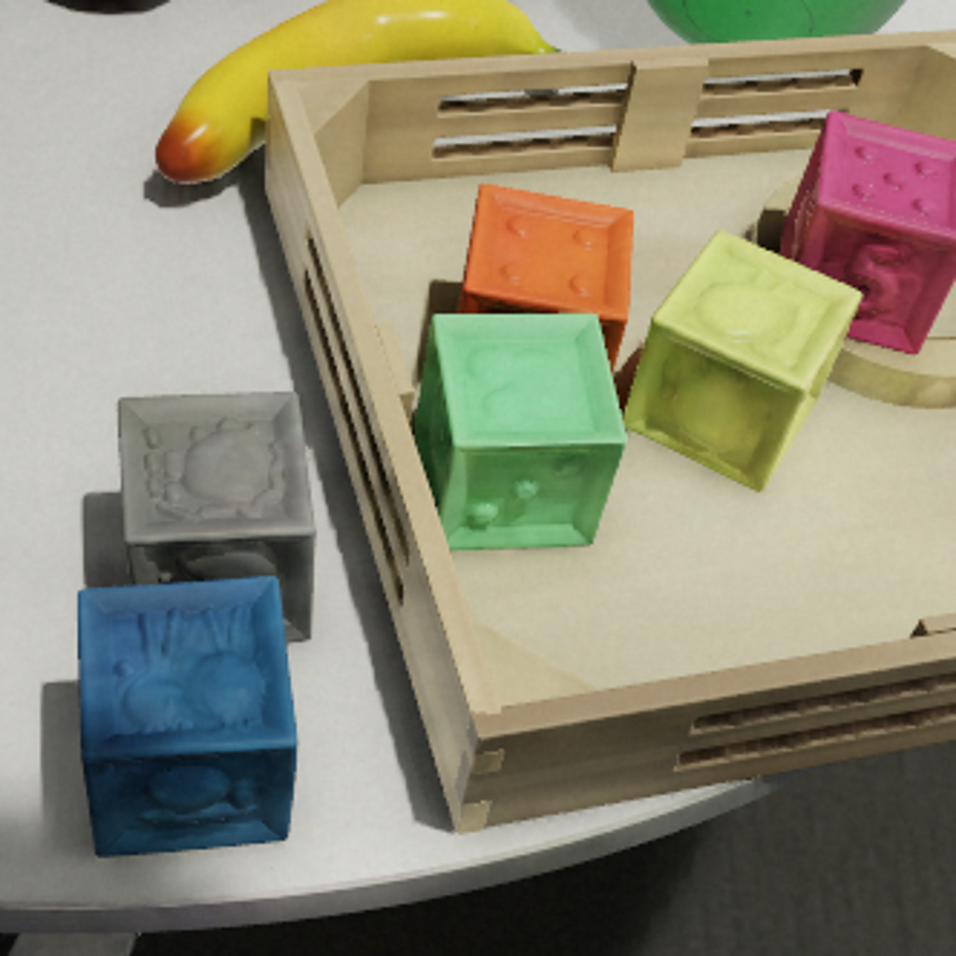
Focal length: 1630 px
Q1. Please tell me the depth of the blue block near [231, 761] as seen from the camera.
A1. I'd say 41.8 centimeters.

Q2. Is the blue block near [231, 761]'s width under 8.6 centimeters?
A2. Yes

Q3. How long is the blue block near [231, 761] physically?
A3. Somewhere around 7.4 centimeters.

